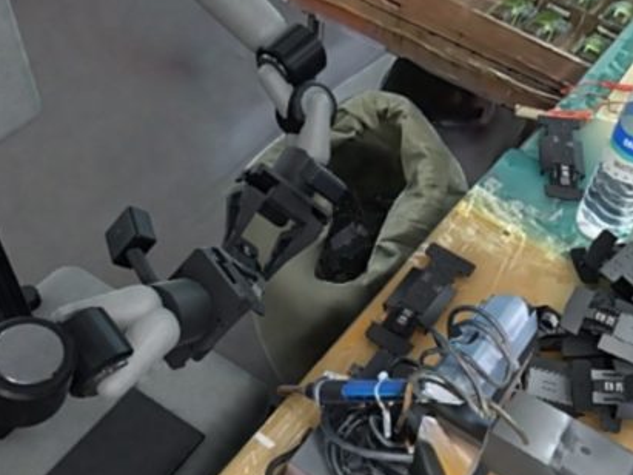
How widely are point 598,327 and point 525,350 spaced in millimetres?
220

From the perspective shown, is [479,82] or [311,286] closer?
[311,286]

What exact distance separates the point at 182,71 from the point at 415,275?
1.517 m

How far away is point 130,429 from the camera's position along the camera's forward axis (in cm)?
118.6

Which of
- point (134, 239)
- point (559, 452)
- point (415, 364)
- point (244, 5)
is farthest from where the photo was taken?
point (244, 5)

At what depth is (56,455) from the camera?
1.164 metres

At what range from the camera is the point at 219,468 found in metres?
1.194

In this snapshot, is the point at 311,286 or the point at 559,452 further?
the point at 311,286

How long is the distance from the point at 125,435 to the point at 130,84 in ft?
3.648

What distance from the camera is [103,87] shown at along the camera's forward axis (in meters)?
2.010

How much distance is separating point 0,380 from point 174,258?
113.4 cm

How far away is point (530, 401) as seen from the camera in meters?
0.437

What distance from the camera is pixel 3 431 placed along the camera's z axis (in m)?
1.165

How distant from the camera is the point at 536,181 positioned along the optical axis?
2.636ft

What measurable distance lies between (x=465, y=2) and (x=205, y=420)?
2.847 ft

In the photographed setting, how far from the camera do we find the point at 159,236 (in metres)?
1.695

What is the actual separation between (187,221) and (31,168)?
0.393m

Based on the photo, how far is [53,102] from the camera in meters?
1.963

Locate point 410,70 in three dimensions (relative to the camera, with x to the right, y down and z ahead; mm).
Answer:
(232, -411, 1850)

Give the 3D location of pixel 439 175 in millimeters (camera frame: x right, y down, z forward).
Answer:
(203, -102, 1229)

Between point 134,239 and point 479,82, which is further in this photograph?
point 479,82

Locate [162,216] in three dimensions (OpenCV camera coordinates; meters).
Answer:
(-0.341, -0.046, 1.733)

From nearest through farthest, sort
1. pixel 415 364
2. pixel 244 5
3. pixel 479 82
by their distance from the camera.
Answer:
pixel 415 364 < pixel 244 5 < pixel 479 82
